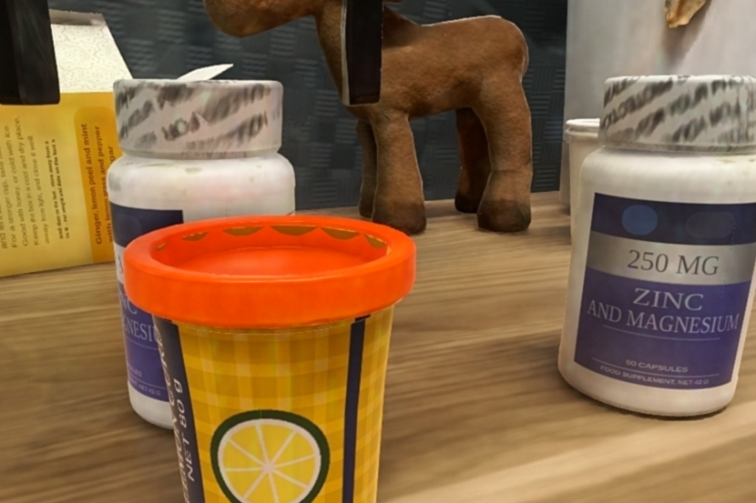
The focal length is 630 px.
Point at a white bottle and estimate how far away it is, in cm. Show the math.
Position in the image: (638, 235)
Opposite edges: (651, 413), (682, 152)
Size in the image = √((682 − 651)² + (413 − 152)²) = 263 px
True size ≈ 6.6 cm
Distance from the camera = focal length × true size / size in the image = 630 × 6.6 / 263 = 15.8 cm
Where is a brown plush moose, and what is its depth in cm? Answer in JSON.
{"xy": [490, 71], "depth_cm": 35.3}
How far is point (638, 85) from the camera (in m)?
0.148
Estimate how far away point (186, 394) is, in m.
0.103
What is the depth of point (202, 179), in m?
0.136
